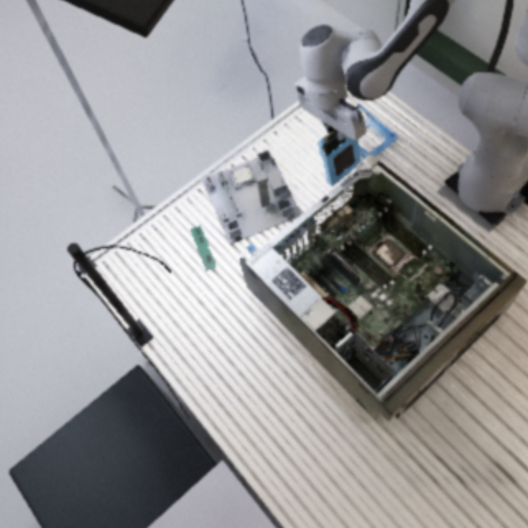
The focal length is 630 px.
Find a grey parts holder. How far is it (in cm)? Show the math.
Pixel: (268, 198)
Edges: (215, 212), (285, 182)
Size in pixels = √((285 − 215)² + (212 − 182)²) = 76 px
Actual size ≈ 20.7 cm
Distance from the camera = focal length × actual size / size in pixels = 630 × 20.7 / 76 = 171.6 cm
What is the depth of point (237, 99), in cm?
294.1
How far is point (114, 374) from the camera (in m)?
2.36
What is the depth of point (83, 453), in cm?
181.6
